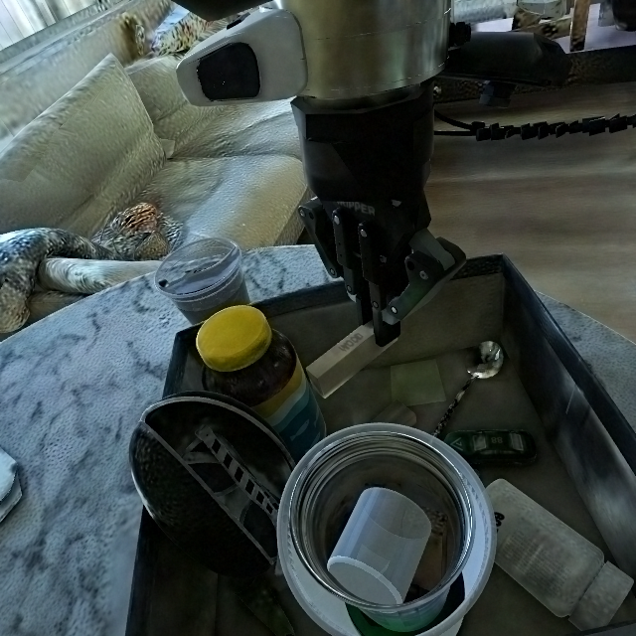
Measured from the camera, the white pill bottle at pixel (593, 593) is 28.0 cm away.
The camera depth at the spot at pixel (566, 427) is 36.0 cm.
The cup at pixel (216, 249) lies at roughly 52.8 cm from the camera.
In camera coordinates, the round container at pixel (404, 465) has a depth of 29.1 cm.
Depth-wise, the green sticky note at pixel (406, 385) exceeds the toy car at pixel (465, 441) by 6.6 cm.
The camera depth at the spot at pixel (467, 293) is 43.5 cm.
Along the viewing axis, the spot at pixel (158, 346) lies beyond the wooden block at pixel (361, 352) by 25.8 cm.
